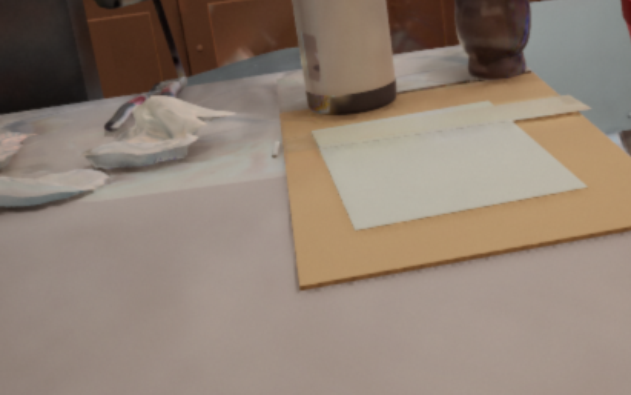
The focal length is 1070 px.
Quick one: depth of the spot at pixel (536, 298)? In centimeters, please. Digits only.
57.7
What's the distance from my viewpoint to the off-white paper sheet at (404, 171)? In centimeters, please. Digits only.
79.5
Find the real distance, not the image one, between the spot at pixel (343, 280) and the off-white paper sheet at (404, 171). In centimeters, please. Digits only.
18.3
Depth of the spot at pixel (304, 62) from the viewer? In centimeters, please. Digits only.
97.1
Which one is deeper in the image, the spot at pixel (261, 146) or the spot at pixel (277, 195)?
spot at pixel (261, 146)
